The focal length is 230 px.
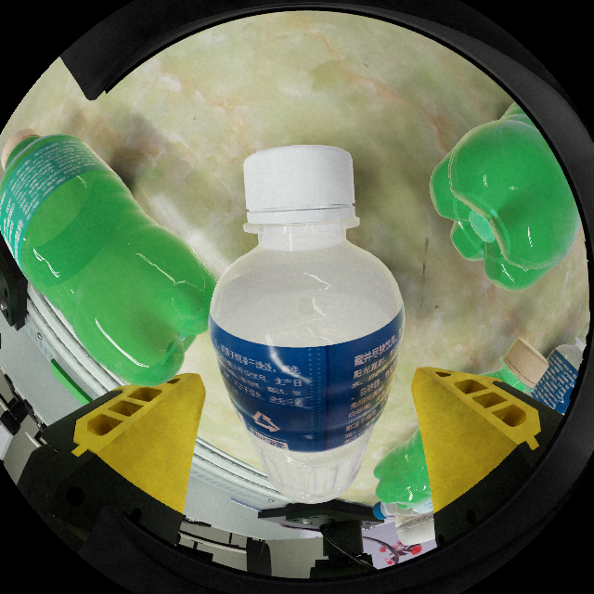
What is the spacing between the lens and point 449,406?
6.1cm

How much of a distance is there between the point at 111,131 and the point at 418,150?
15.5cm

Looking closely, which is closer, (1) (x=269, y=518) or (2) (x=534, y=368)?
(2) (x=534, y=368)

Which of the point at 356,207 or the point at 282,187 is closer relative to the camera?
the point at 282,187

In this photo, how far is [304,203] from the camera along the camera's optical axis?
0.159 ft

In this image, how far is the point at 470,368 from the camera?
5.07 inches

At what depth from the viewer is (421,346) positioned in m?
0.121

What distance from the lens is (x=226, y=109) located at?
7.5cm

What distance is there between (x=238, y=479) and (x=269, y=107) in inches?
13.12

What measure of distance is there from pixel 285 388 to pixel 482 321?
0.134 m

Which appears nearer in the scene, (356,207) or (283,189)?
(283,189)

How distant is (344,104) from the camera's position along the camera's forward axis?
73 millimetres

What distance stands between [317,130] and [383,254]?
0.204ft

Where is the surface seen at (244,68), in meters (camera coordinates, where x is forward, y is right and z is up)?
(0.066, -0.023, 0.101)

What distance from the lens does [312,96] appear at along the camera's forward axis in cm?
7.2

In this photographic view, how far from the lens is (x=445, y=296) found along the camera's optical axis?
0.352 feet

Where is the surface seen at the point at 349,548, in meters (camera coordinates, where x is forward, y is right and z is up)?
(0.186, 0.075, -0.358)
